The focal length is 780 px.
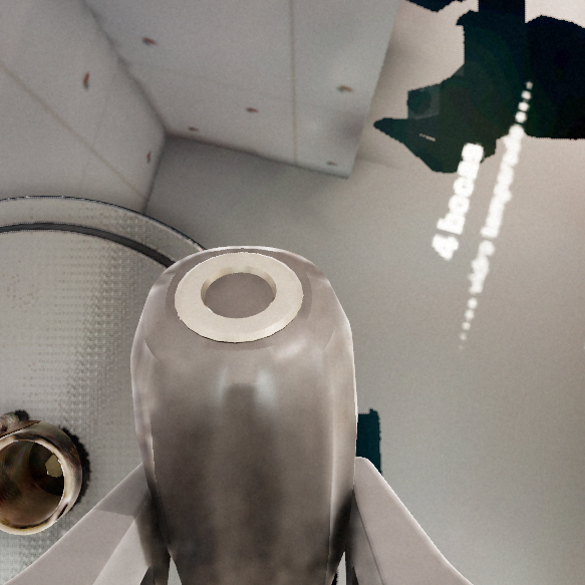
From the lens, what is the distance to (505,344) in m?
0.240

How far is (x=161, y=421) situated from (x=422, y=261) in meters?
0.173

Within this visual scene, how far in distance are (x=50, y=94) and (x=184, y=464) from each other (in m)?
0.195

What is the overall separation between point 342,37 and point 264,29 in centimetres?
2.5

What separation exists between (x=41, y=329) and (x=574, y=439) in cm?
16.4

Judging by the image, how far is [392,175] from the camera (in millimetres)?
243

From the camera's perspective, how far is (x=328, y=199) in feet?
0.798

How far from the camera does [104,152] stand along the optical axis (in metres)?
0.245

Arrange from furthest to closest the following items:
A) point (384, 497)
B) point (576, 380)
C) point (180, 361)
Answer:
point (576, 380) → point (384, 497) → point (180, 361)

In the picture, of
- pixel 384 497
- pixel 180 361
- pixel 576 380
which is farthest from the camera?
pixel 576 380

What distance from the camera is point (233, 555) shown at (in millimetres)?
93

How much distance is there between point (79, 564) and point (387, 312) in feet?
0.562

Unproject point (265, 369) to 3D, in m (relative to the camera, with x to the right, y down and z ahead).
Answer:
(-0.003, 0.007, 0.075)

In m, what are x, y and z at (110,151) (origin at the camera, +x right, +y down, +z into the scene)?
(-0.057, -0.045, 0.245)

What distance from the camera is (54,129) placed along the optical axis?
0.245 m

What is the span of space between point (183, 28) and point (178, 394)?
196 mm

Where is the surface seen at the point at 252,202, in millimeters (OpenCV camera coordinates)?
(-13, -28, 243)

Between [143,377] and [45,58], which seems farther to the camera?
[45,58]

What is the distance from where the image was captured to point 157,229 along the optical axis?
0.785ft

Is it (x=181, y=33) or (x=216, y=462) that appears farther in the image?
(x=181, y=33)

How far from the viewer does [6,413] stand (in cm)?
22.8

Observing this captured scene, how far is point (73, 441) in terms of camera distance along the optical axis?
0.231 m

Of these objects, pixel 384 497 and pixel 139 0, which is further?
pixel 139 0
